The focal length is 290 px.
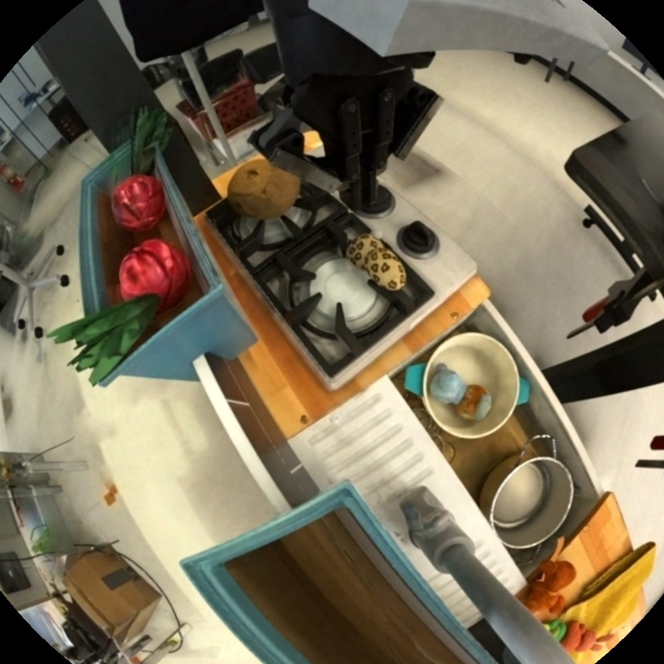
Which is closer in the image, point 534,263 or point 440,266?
point 440,266

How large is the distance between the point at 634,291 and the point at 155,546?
1.41 m

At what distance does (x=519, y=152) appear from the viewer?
1.14 meters

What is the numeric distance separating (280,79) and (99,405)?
5.086ft

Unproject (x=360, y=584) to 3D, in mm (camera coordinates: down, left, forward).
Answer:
(163, -18, 136)

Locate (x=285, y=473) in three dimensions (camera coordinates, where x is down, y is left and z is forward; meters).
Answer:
(0.109, 0.036, 0.202)

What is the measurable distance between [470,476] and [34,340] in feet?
6.84

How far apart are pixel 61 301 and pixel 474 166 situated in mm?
2271

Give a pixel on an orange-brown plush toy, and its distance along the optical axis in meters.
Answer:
[551,573], 0.168 meters

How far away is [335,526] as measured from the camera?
0.495 feet

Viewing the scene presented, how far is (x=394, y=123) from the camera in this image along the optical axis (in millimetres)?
175

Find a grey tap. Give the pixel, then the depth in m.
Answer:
(418, 497), 0.192 m

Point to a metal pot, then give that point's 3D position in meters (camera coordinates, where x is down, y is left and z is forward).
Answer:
(542,486), at (0.220, -0.302, 0.295)

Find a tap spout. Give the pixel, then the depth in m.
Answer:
(488, 600), 0.088 m

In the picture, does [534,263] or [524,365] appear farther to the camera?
[534,263]

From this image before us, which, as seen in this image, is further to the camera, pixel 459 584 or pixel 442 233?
pixel 442 233

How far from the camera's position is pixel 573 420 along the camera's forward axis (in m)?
0.74

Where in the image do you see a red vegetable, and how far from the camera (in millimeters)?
(162,289), 160 millimeters

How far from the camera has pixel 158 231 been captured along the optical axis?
23.5 centimetres

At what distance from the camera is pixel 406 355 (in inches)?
11.42

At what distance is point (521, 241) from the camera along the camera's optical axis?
3.166ft

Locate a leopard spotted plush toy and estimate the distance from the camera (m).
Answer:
(366, 259), 0.253 m

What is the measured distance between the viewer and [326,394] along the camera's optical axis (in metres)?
0.28
